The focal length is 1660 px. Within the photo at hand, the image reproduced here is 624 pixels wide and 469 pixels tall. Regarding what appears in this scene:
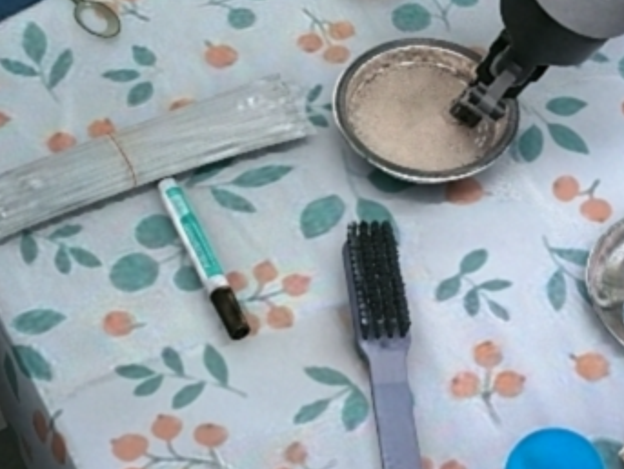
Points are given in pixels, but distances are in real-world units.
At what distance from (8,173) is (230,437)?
0.247 metres

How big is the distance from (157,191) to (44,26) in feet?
0.594

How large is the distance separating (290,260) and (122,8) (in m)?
0.269

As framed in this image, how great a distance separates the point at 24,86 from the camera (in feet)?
4.041

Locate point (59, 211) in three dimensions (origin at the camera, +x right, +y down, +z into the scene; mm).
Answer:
(-176, -16, 1147)

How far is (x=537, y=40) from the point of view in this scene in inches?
41.83

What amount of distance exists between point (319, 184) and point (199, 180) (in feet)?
0.284

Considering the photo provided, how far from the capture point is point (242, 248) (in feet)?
3.798

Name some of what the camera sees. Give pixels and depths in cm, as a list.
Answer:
- brush (392, 331): 109.8 cm
- steel bowl (412, 51): 123.1 cm

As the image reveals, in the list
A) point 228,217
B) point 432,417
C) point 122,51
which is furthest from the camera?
point 122,51

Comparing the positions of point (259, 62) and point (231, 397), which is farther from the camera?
point (259, 62)

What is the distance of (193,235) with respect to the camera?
44.97 inches

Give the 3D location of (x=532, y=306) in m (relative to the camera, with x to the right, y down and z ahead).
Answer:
(0.151, 0.049, 1.141)

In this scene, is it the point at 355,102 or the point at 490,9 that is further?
the point at 490,9

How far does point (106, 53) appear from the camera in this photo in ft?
4.122

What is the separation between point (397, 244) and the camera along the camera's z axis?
3.717ft

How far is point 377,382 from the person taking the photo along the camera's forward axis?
1.090m

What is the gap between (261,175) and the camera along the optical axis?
3.927 feet
